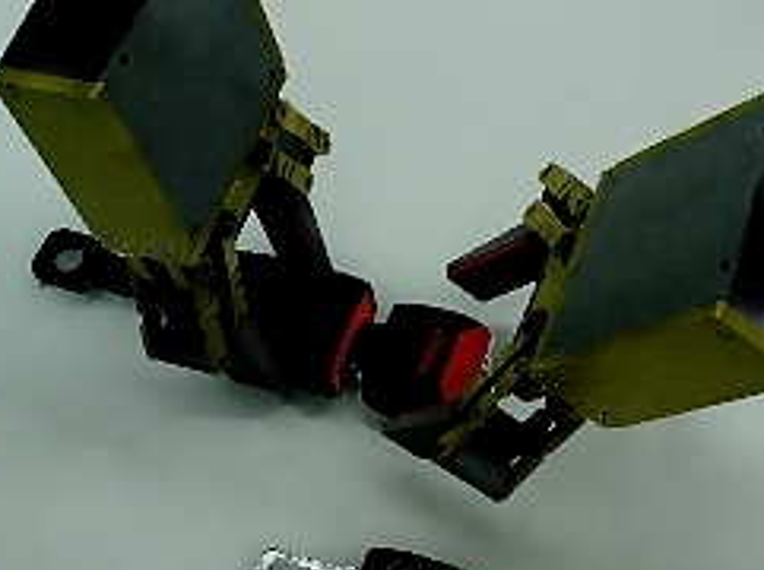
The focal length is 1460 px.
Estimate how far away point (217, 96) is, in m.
0.512
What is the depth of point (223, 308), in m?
0.576
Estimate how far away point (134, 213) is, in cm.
50.4
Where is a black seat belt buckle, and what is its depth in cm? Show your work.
Pixel: (299, 292)
Opposite edges: (278, 367), (313, 262)
Size in pixels = √((313 - 278)² + (367 - 262)²) = 111 px
Real size ≈ 5.0 cm
Depth = focal length × real size / size in pixels = 1460 × 5.0 / 111 = 65.8 cm
